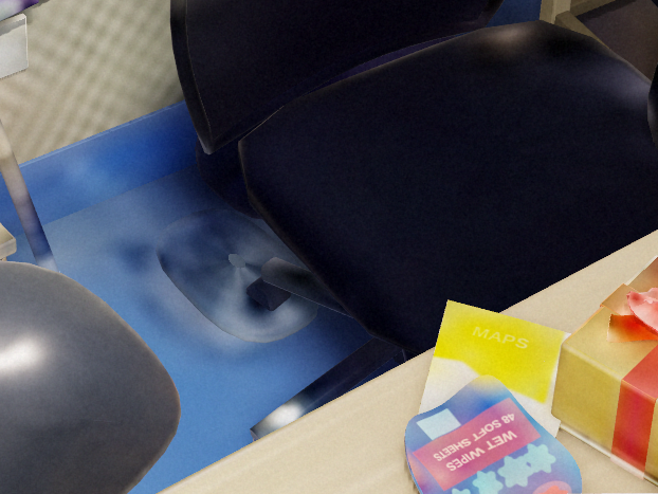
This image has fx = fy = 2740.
The surface at <16, 325> vs the surface at <579, 434>: is the first one farther from the camera? (yes/no) no
What distance is the surface at <23, 441> from the camera at? A rough figure will do. 1.7 m
What is the distance between the camera and the surface at <529, 486>? A rough figure will do. 2.8 m
depth of the surface at <104, 359>
A rough figure will do. 1.7 m
